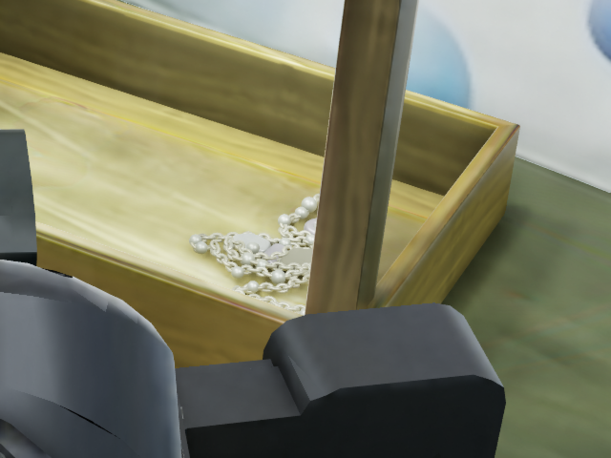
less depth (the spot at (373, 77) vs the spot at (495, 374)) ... The spot at (495, 374).
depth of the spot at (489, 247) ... 72.3 cm.
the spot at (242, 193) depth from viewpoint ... 72.9 cm.
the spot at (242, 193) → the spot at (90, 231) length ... 6.1 cm.
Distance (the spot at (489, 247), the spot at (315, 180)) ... 6.9 cm.
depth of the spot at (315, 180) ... 74.1 cm.
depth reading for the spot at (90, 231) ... 70.0 cm.
